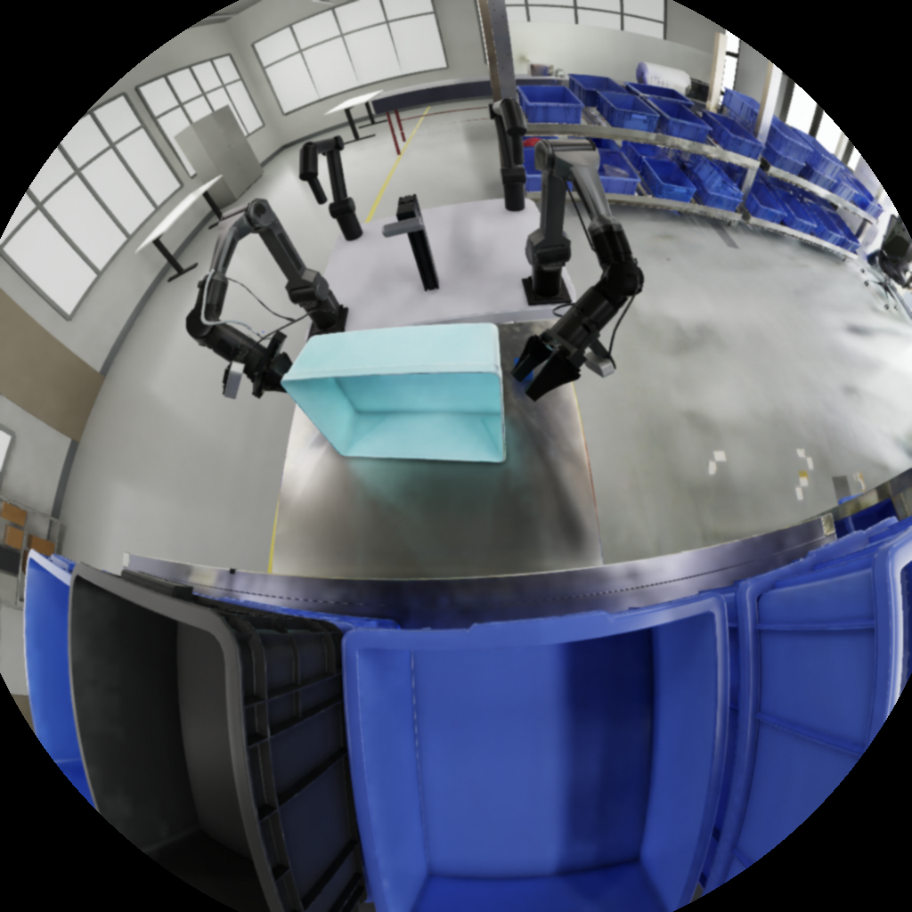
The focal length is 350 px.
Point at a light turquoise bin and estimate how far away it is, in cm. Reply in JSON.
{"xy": [378, 393], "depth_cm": 64.4}
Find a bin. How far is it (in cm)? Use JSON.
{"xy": [616, 768], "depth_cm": 29.7}
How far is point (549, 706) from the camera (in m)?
0.356
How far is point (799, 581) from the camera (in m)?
0.189
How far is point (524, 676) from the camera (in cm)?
37.9
